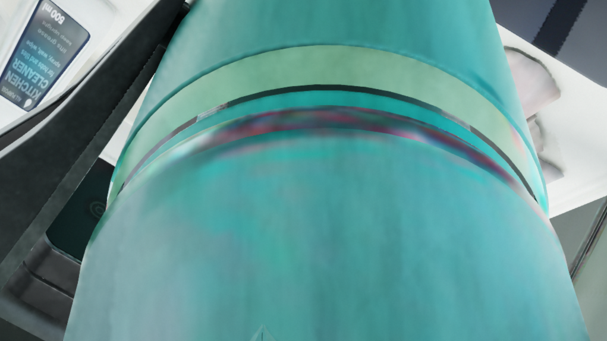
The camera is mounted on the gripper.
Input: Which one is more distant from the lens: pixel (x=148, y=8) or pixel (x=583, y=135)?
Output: Pixel (x=583, y=135).
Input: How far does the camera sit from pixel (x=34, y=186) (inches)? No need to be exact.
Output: About 5 inches.
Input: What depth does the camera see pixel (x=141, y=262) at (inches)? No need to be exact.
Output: About 3 inches.
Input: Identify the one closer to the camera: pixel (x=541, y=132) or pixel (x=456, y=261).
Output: Pixel (x=456, y=261).
